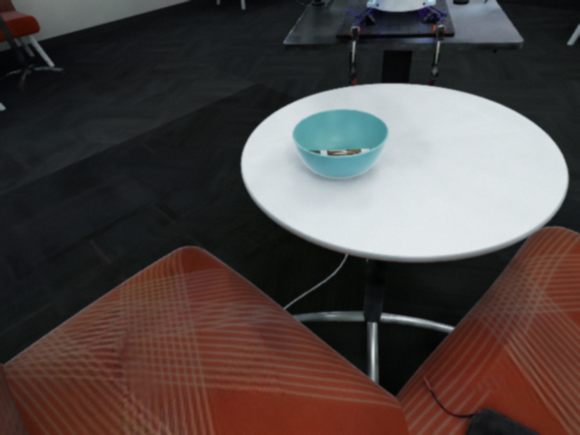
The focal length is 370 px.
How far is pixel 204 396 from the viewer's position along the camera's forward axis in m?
0.667

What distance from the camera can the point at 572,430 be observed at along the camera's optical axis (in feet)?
1.914

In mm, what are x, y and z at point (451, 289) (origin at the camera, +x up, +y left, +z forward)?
(-253, -568, 1314)

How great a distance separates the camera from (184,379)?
694 millimetres

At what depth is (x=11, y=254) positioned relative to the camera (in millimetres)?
1638

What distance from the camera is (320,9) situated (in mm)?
1258

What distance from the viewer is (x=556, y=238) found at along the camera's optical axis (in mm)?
893

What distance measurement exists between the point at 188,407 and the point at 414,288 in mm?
920

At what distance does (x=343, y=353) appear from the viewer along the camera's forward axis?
1169mm

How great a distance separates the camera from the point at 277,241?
1.561 meters

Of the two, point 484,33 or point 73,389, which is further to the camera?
point 484,33

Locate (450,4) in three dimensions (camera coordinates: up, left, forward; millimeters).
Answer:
(673, -508, 1180)

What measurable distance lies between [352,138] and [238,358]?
485mm

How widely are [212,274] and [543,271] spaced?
0.742 m

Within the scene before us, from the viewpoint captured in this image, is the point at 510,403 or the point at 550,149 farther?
the point at 550,149

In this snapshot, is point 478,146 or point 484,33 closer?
point 478,146

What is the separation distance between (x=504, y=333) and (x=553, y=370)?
9.2 cm
